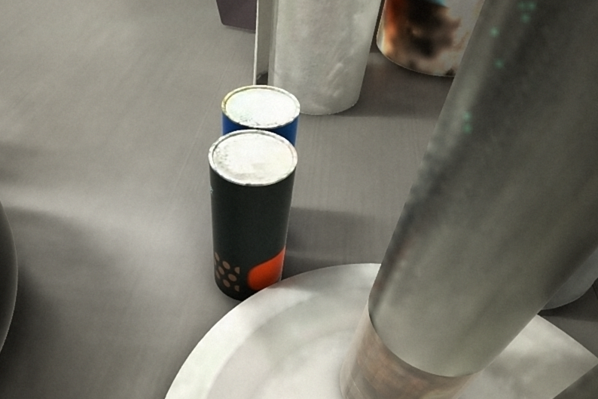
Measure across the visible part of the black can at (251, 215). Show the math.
Physical span: about 3.8 cm
Endpoints: (211, 215), (289, 215)
Apparent span = 289 - 211 = 78 px
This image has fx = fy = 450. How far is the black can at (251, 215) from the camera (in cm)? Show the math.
Depth = focal length * physical span / apparent span = 450 * 3.8 / 78 = 21.9 cm
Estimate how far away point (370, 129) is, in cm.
37.5
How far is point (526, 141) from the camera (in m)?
0.093
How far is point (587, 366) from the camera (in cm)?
21.4
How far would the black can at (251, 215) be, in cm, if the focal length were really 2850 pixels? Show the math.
Depth = focal length * physical span / apparent span = 2850 * 3.8 / 78 = 138.8 cm
